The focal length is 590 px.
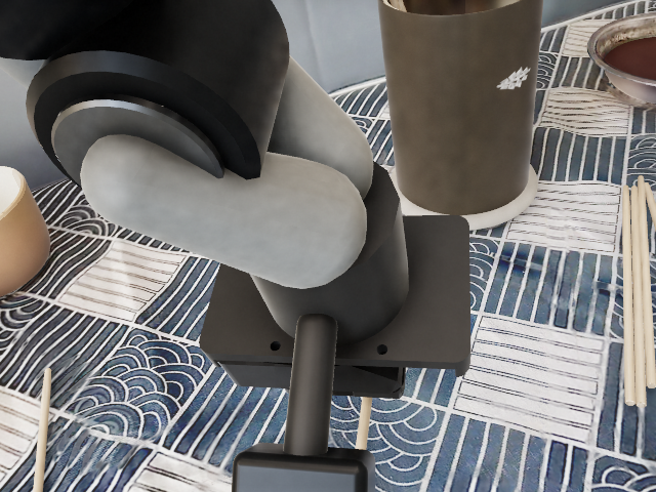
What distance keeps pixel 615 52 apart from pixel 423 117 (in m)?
0.292

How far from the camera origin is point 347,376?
8.97 inches

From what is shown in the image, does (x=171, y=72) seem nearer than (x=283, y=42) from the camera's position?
Yes

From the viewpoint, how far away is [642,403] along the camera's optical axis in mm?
322

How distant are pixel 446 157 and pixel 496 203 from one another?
6.0 cm

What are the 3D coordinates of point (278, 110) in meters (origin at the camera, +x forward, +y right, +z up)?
(0.174, -0.015, 0.040)

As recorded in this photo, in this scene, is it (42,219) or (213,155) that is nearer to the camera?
(213,155)

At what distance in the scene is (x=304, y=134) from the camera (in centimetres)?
17.6

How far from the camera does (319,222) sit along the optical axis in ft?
0.532

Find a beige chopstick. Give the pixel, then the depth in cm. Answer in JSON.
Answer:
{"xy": [365, 424], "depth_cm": 29.0}

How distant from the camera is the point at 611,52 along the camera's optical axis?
576mm

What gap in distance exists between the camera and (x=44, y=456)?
0.356m

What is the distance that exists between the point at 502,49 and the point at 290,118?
0.241 metres

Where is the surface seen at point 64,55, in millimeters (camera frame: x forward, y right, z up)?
(127, -57, 41)

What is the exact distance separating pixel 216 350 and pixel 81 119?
0.374ft

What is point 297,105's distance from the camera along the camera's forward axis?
0.574 feet

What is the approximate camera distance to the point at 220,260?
0.160 meters

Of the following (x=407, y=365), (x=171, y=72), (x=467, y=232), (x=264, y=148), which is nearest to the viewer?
(x=171, y=72)
